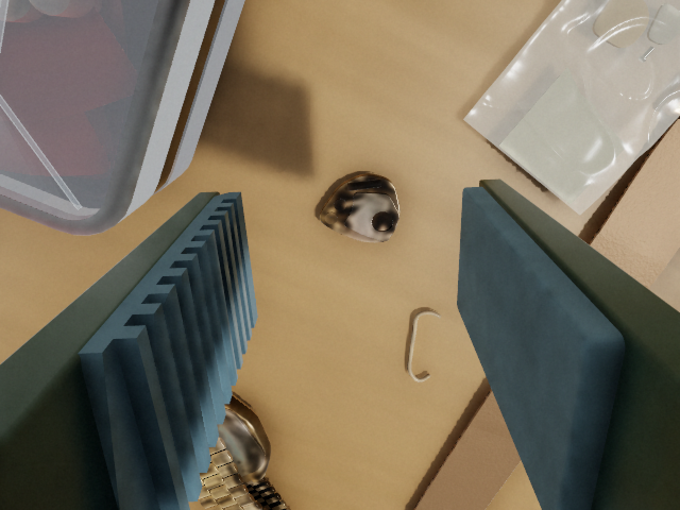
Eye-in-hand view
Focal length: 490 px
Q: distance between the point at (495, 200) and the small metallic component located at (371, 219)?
Roughly 2.4 inches in a straight line.
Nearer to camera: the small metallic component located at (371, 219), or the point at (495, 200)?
It looks like the point at (495, 200) is nearer.
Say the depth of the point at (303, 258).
Roughly 5.5 inches from the viewpoint.
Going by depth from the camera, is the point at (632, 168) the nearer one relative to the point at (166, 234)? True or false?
False.
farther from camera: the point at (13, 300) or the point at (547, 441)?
The point at (13, 300) is farther.
